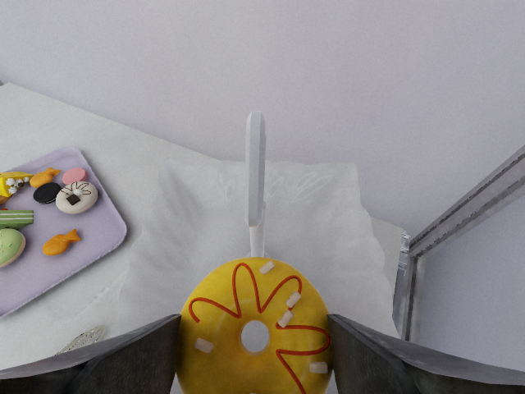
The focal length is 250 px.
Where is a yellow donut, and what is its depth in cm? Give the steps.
Position in the image: (278, 302)
Opposite edges: (179, 325), (328, 325)
Size in pixels = 328 - 179 = 149 px
Actual size: about 6.0 cm
Depth = focal length * actual size / size in pixels = 250 * 6.0 / 149 = 10.1 cm
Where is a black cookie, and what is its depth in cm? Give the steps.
Position in the image: (52, 190)
Opposite edges: (41, 203), (52, 182)
Size in pixels = sqrt((52 - 41)^2 + (203 - 182)^2) = 24 px
Actual size: about 4.8 cm
Depth = focal length * actual size / size in pixels = 250 * 4.8 / 24 = 50.0 cm
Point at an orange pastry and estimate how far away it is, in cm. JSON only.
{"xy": [34, 180], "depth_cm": 48.3}
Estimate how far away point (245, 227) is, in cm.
18.2
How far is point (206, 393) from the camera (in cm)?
8.8
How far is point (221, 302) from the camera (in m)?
0.10
